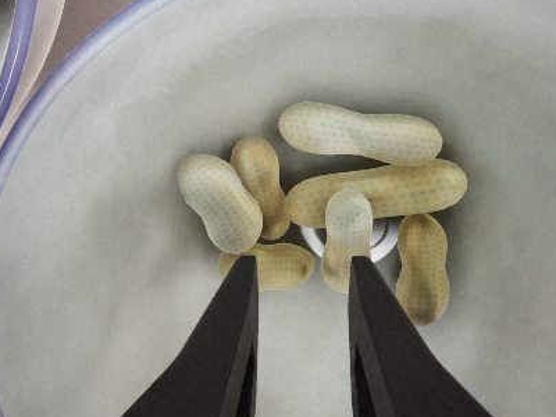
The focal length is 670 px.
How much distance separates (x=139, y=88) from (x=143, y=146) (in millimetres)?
23

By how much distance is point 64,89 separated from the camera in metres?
0.100

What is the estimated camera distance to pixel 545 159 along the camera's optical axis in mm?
147

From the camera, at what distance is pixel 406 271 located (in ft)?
0.537

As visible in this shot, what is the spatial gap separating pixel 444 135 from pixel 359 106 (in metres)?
0.021

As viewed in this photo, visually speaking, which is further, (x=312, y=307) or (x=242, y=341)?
(x=312, y=307)

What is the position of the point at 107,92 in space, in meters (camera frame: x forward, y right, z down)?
(0.111, -0.028, -0.019)

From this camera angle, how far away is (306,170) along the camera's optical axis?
16.5cm

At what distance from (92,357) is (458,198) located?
8.9 cm

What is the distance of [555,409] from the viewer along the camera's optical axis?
0.501 feet

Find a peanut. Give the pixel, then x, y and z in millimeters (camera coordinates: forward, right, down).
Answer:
[344, 239], at (146, 14, 7)

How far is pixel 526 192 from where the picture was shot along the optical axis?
0.155 metres

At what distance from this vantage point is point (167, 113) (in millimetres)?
140

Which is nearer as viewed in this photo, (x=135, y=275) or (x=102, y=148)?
(x=102, y=148)

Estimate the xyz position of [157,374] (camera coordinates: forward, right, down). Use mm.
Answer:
(160, -28, 39)

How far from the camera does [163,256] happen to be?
0.530 ft

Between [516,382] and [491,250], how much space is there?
3.2cm

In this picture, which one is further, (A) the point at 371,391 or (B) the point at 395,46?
(B) the point at 395,46
